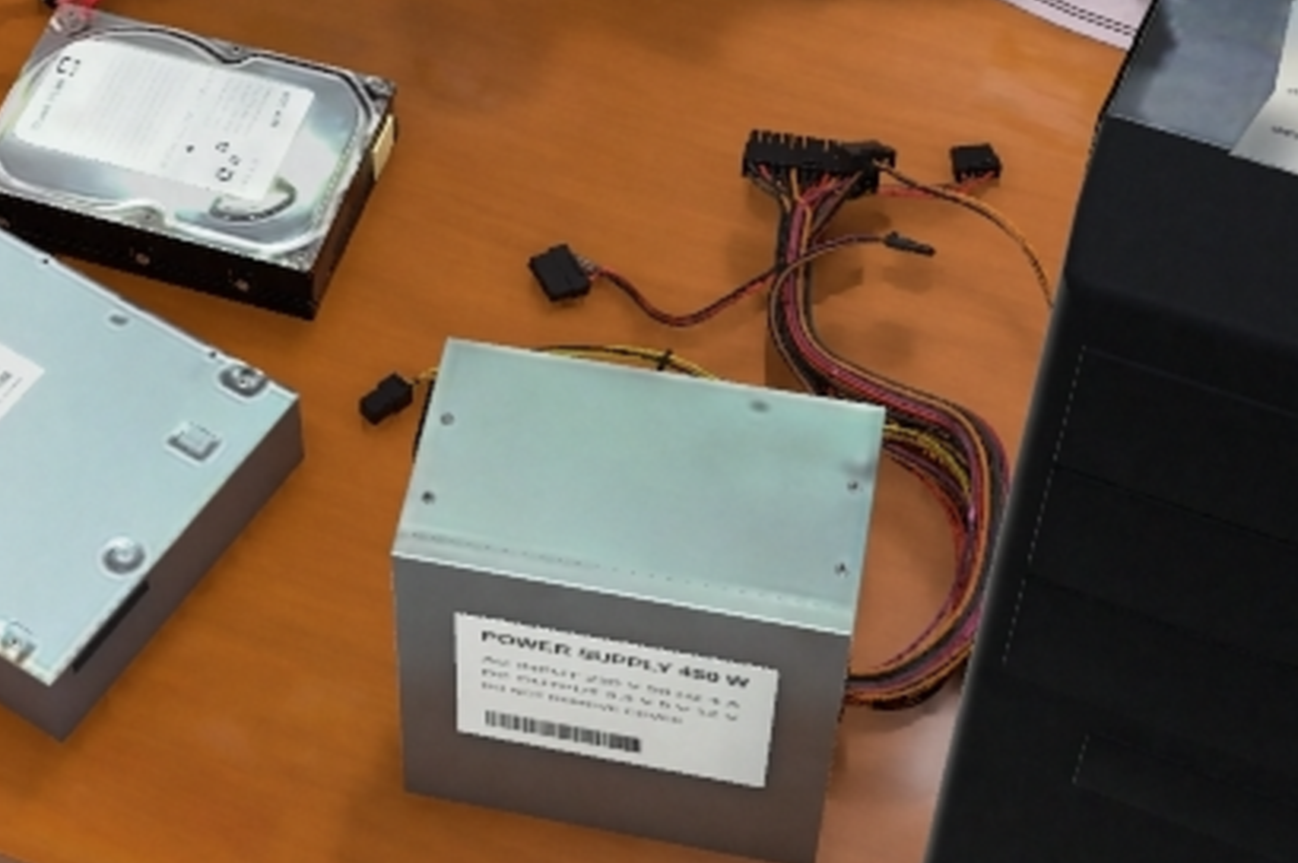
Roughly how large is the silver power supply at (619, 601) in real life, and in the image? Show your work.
Physical size ≈ 14.0 cm
Edges: (390, 565), (853, 639)
Size in pixels = √((853 - 390)² + (639 - 565)²) = 469 px
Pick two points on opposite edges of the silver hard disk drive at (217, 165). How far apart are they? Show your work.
Physical size ≈ 15.0 cm
Edges: (0, 109), (364, 204)
Size in pixels = √((364 - 0)² + (204 - 109)²) = 376 px
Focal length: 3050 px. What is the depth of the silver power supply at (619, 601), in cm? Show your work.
Depth = focal length · physical size / size in pixels = 3050 · 14.0 / 469 = 91.0 cm
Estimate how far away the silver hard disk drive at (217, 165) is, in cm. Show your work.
Depth = focal length · physical size / size in pixels = 3050 · 15.0 / 376 = 121.7 cm
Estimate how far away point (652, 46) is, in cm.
125.8
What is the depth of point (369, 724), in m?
1.06
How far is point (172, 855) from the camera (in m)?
1.04
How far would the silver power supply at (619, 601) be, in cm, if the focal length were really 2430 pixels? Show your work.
Depth = focal length · physical size / size in pixels = 2430 · 14.0 / 469 = 72.5 cm
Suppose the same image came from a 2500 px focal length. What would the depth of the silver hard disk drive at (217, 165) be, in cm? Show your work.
Depth = focal length · physical size / size in pixels = 2500 · 15.0 / 376 = 99.7 cm
